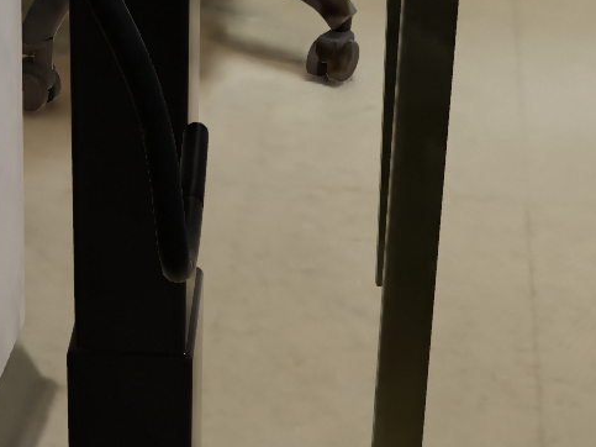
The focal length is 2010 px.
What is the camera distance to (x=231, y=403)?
5.855 ft

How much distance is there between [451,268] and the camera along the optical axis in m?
2.045

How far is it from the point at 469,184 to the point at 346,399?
1.642ft

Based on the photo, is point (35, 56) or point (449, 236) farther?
point (35, 56)

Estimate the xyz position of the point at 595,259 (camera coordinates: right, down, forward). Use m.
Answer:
(0.308, 0.038, 2.079)

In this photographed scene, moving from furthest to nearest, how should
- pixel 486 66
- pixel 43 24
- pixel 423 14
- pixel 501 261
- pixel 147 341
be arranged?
pixel 486 66 > pixel 43 24 > pixel 501 261 > pixel 147 341 > pixel 423 14

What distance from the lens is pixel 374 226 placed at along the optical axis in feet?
6.973

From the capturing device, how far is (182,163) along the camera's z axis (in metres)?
0.448

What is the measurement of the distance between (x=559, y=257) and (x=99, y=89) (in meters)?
1.387

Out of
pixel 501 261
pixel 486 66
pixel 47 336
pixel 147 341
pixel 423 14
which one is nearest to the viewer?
pixel 423 14

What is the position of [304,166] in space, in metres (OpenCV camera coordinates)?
(0.007, -0.065, 2.258)

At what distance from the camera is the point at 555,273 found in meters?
2.046

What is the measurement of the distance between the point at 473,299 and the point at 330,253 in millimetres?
166

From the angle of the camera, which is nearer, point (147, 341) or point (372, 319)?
point (147, 341)

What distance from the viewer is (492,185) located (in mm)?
2234

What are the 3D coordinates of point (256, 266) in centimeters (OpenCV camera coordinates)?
(-4.2, 4.3, 202.9)

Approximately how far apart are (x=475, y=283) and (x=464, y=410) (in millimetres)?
251

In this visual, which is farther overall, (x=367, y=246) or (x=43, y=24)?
(x=43, y=24)

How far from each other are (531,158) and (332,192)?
0.257m

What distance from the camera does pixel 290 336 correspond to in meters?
1.900

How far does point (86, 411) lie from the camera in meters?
0.796

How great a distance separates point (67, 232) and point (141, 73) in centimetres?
173.0

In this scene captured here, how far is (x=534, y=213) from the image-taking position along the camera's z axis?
2.175m
